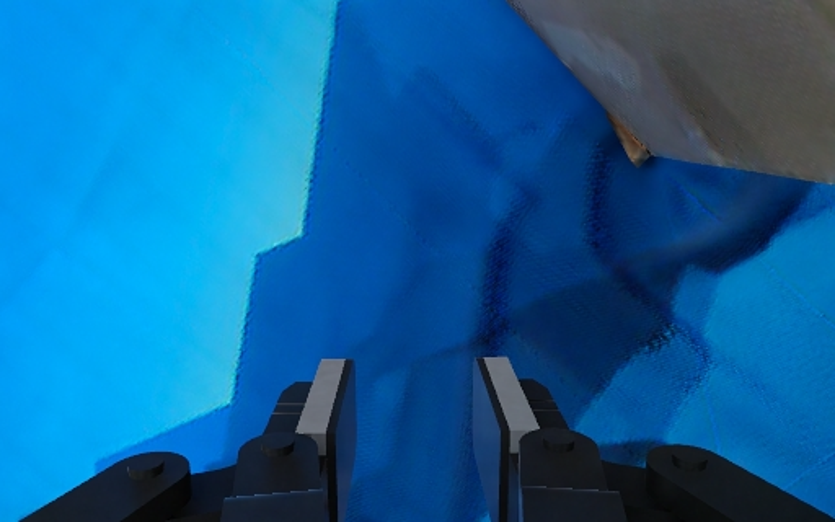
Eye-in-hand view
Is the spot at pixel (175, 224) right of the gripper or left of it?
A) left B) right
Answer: A
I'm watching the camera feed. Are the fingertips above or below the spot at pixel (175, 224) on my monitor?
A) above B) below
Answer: B
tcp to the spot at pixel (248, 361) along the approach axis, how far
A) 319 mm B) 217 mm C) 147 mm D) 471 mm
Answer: A
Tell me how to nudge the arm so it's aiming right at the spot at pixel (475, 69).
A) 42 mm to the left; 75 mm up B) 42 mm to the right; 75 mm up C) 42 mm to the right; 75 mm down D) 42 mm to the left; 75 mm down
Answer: B
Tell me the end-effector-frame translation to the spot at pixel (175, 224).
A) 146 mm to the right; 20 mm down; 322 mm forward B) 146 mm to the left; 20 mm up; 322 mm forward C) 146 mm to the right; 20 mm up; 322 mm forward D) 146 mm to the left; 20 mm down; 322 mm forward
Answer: D
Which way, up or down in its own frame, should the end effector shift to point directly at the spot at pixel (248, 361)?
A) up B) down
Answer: B
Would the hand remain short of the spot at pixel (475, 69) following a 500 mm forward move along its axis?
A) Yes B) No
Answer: B
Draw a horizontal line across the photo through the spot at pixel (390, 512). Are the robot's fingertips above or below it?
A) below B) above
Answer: B
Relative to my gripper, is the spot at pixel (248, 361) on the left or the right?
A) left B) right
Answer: A
